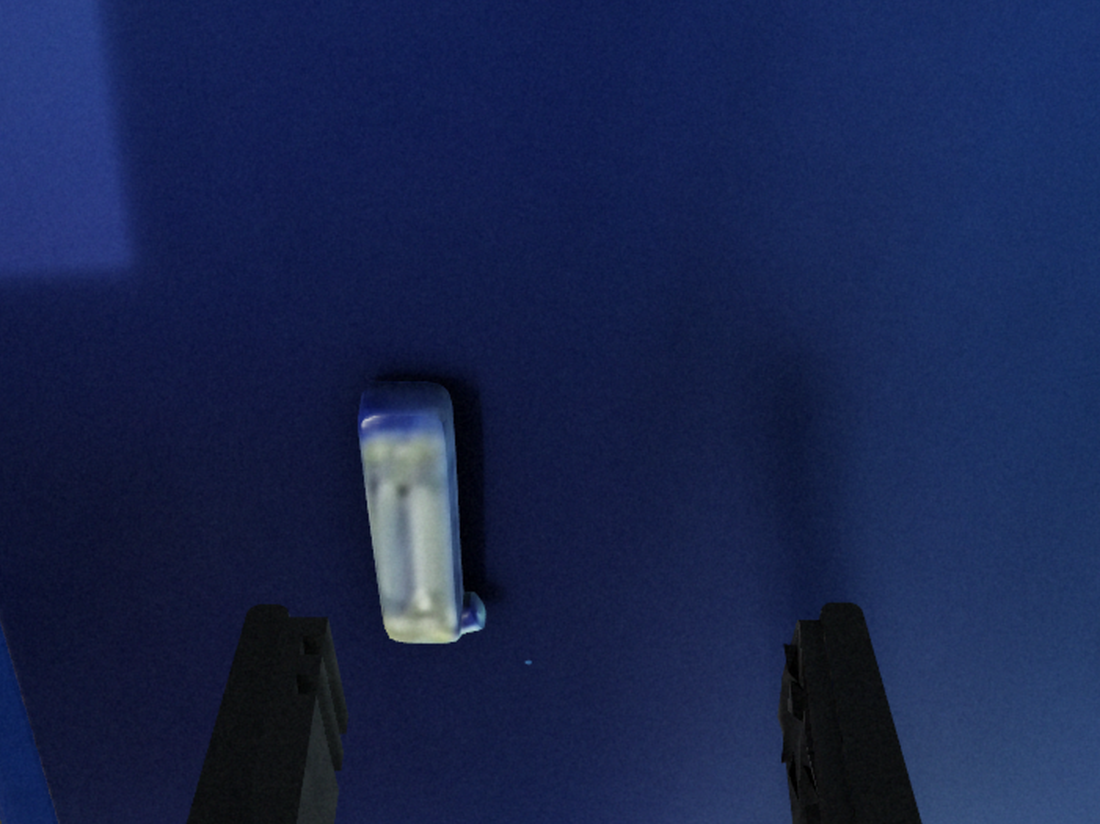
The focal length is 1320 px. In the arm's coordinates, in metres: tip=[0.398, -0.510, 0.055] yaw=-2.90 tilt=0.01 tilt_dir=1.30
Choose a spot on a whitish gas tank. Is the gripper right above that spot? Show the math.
Whitish gas tank: pixel (404, 452)
Spot straight below the gripper: (559, 163)
Offset right in the image: about -0.025 m
Offset up in the image: about -0.047 m
Image right, in the arm's axes = (cos(yaw), sin(yaw)) = (cos(-2.90), sin(-2.90)) = (-0.971, -0.239)
Image up, in the arm's axes = (-sin(yaw), cos(yaw)) = (0.239, -0.971)
Move = offset right * image right + offset up * image up = -0.025 * (-0.971, -0.239) + (-0.047) * (0.239, -0.971) = (0.013, 0.052) m
Target = tip + move = (0.398, -0.510) + (0.013, 0.052) = (0.411, -0.458) m
Length of the move = sqrt(0.013^2 + 0.052^2) = 0.054 m
Lined up (within 0.02 m)? 0.054 >= 0.02, so no
